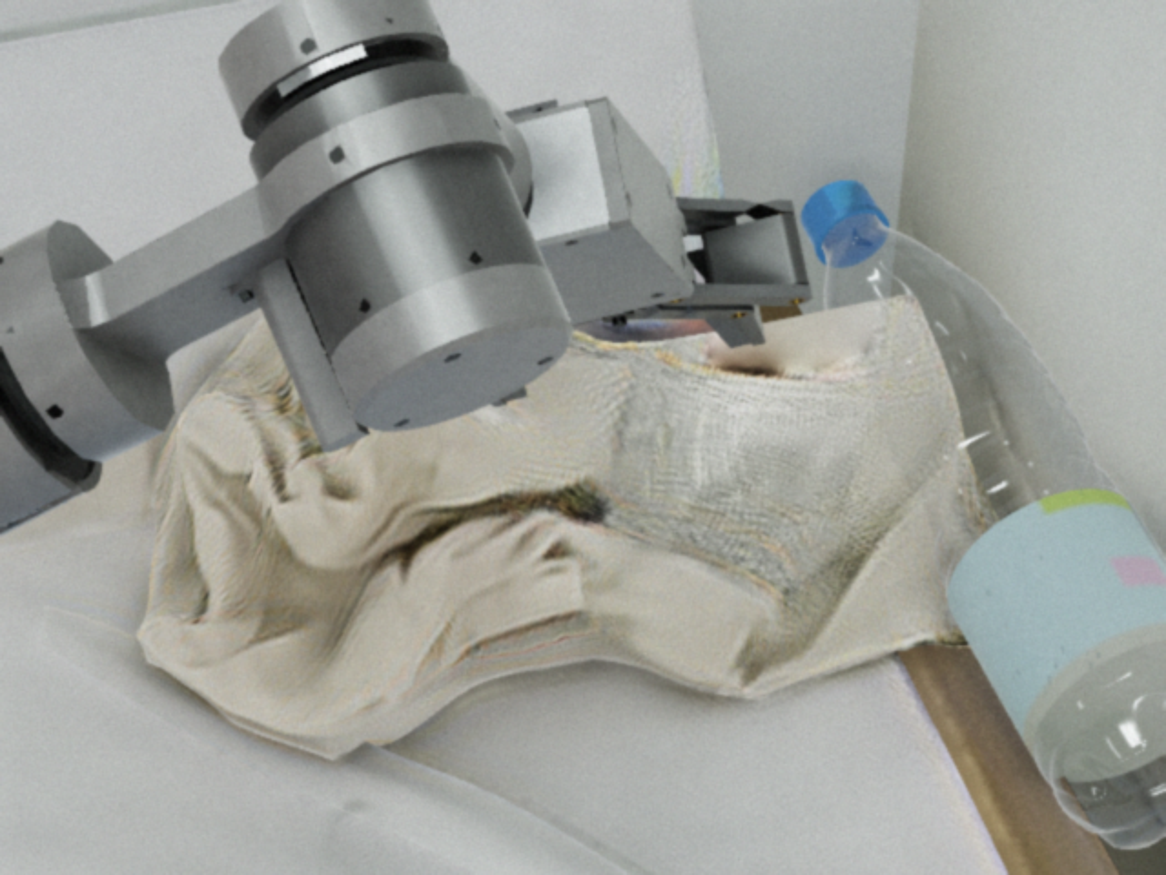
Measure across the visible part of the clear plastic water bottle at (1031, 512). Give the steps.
Actual size ~ 7.3 cm
Edges: (936, 566), (1104, 472)
Apparent size = sqrt((1104 - 936)**2 + (566 - 472)**2) = 193 px
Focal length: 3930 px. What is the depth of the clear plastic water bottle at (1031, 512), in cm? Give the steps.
Depth = focal length * actual size / apparent size = 3930 * 7.3 / 193 = 148.6 cm
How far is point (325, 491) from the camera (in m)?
1.430
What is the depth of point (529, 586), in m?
1.452
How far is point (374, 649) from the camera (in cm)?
142.7
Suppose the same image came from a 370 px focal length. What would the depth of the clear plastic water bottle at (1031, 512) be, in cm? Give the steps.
Depth = focal length * actual size / apparent size = 370 * 7.3 / 193 = 14.0 cm
